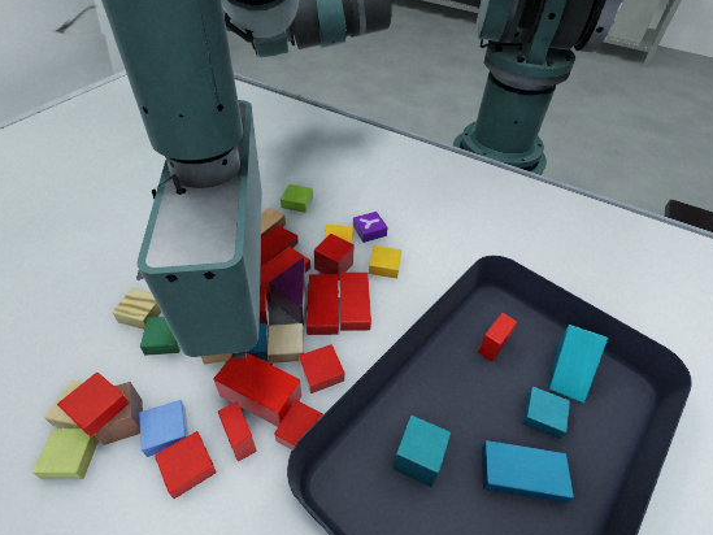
the blue block at [166, 421] depth - 12.9 inches
the long red block at [252, 386] / the blue block at [166, 421] distance - 2.5 inches
depth of the small wood block at [283, 338] - 14.9 inches
depth at the red rectangular block at [350, 287] - 16.4 inches
depth to the teal block at [577, 355] - 14.2 inches
the long red block at [252, 386] depth estimate - 13.1 inches
less depth (the red cube at [331, 249] vs pixel [200, 104]) - pixel [200, 104]
camera-nearest of pixel [279, 400] and pixel [208, 330] - pixel [208, 330]
